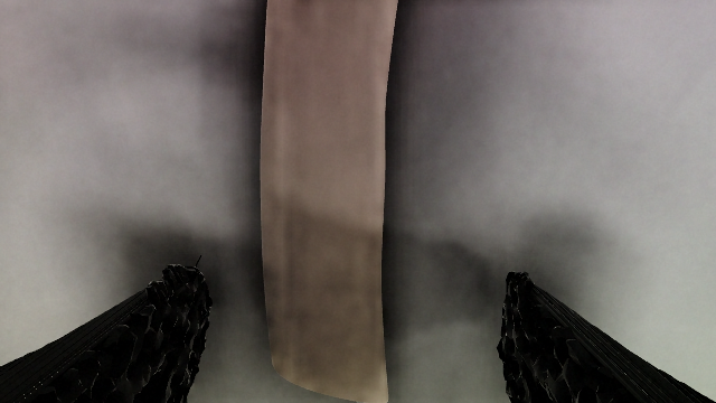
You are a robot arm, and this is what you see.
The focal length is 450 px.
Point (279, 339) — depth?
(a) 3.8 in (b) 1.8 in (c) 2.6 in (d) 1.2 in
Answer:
(a) 3.8 in
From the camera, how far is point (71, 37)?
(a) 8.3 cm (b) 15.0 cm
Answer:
(a) 8.3 cm
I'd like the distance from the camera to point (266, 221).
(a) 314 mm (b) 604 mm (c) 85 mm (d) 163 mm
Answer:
(c) 85 mm
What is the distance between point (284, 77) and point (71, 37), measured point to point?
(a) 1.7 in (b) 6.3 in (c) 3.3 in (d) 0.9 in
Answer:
(a) 1.7 in
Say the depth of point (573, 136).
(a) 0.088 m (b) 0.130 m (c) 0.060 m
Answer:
(a) 0.088 m
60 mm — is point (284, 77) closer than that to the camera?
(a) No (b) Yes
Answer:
(a) No
